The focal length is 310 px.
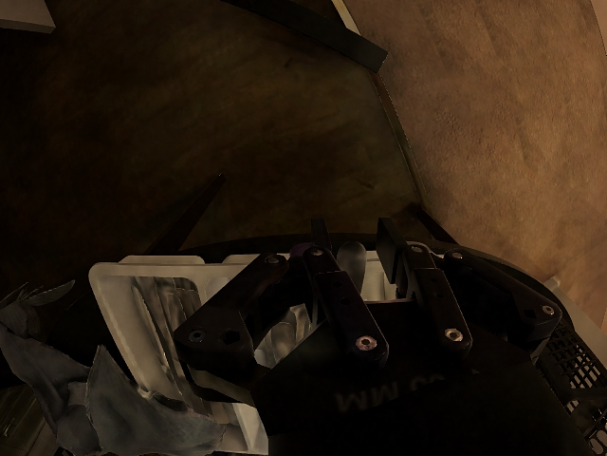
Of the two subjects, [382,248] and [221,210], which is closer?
[382,248]

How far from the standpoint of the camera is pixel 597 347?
75.4cm

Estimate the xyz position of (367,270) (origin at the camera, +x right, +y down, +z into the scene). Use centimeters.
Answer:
(4.2, 2.8, 19.5)

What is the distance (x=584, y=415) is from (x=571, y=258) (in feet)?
4.585

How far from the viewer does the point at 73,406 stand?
286mm

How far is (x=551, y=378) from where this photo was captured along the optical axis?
19.8cm

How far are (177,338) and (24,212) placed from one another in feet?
4.994

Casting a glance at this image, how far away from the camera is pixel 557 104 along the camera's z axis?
0.833 meters

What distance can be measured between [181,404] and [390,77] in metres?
0.939

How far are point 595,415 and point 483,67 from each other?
1011mm

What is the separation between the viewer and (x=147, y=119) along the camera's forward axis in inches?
34.10

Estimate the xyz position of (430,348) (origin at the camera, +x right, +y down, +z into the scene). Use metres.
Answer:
(0.036, 0.034, 0.078)

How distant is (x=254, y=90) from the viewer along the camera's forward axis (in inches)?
33.41

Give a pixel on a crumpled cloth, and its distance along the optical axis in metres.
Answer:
(131,427), 0.270 metres

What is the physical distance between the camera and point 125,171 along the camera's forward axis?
0.932m

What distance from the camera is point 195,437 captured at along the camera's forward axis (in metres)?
0.258

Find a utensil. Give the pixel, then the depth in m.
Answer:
(156, 342), 0.263 m

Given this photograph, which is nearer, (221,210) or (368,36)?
(368,36)

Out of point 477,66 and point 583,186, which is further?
point 583,186
